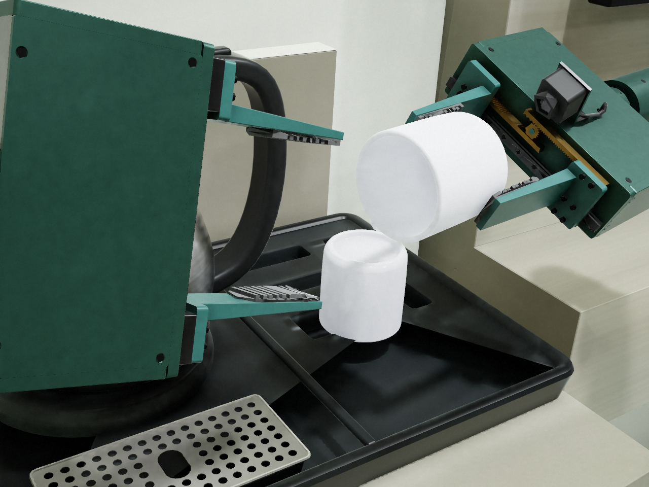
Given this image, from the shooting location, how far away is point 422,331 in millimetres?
684

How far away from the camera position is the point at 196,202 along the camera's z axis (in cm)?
36.2

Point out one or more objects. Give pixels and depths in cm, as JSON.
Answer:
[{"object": "white cup", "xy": [426, 163], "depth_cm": 51.1}, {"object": "steel drip grate", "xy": [261, 440], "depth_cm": 51.8}]

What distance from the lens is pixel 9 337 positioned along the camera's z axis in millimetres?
316

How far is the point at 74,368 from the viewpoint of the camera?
33.6cm

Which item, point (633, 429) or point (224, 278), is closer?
point (224, 278)

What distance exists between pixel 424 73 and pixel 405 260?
1.122 ft

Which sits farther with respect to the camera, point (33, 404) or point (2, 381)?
point (33, 404)

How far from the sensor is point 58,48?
1.022 feet

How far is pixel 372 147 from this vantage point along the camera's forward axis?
47.4cm

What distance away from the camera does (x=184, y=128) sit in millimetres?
352

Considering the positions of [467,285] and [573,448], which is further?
[467,285]

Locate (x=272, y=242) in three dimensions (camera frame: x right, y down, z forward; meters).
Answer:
(-0.049, -0.001, 0.758)

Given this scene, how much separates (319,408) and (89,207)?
0.303 meters

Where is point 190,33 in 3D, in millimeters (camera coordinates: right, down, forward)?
(-117, -184, 715)

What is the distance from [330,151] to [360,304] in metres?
0.252

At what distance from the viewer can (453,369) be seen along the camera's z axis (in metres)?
0.637

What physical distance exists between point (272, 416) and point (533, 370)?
22.7 cm
